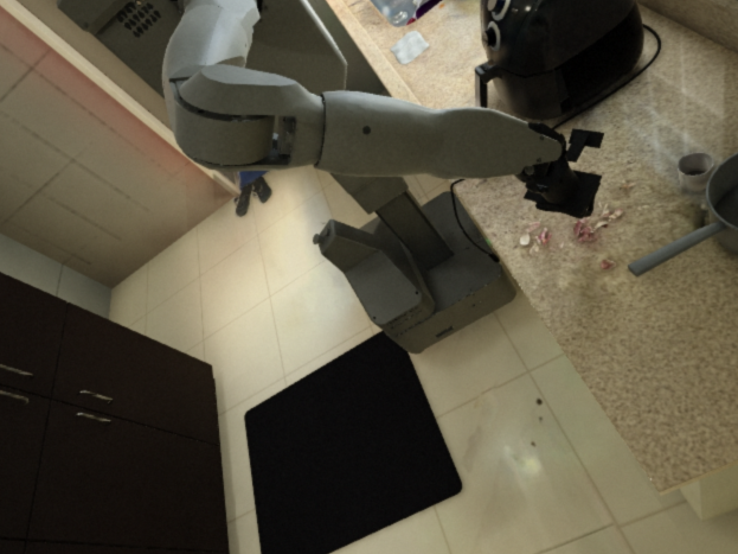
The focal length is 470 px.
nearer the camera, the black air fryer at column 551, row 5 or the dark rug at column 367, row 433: the black air fryer
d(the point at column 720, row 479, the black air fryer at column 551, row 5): 0.88 meters
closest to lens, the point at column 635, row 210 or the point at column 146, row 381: the point at column 635, row 210
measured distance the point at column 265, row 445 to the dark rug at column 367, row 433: 0.54 meters
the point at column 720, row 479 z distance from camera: 0.85 meters
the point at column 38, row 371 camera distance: 1.61 meters
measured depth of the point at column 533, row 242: 0.98 meters
